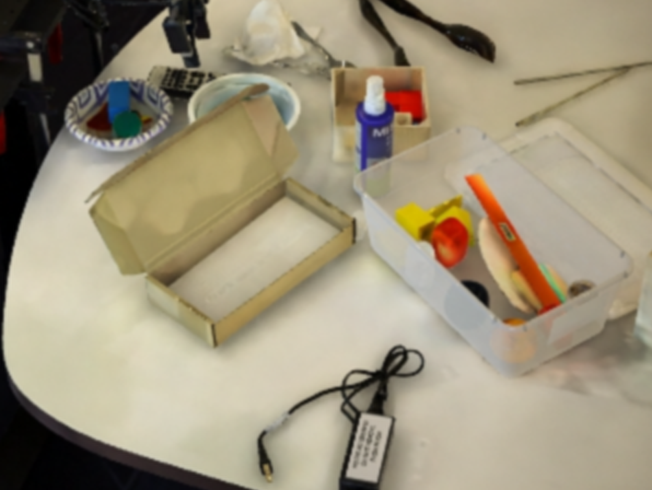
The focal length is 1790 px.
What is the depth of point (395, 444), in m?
2.10
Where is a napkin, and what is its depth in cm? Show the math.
Position in the image: (271, 30)
Edges: (245, 20), (300, 55)
Apparent span = sqrt((300 - 245)**2 + (55 - 20)**2) = 65 px
Physical span ~ 9.9 cm
Depth = focal length * physical span / apparent span = 1790 * 9.9 / 65 = 272.6 cm
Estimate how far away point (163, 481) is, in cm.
302.4
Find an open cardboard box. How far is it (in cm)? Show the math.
Position in the image: (196, 164)
Edges: (167, 138), (274, 300)
Apparent span = sqrt((274 - 167)**2 + (300 - 138)**2) = 194 px
Physical span ~ 24.6 cm
Depth = focal length * physical span / apparent span = 1790 * 24.6 / 194 = 227.0 cm
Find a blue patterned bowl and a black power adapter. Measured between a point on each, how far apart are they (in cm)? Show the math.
Blue patterned bowl: at (153, 104), depth ~ 255.1 cm
Black power adapter: at (371, 474), depth ~ 203.3 cm
Offset across the image ~ 51.5 cm
Depth offset = 255.1 - 203.3 = 51.8 cm
Distance = sqrt(offset across the image**2 + depth offset**2) = sqrt(51.5**2 + 51.8**2) = 73.0 cm
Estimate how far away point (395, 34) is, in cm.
268.2
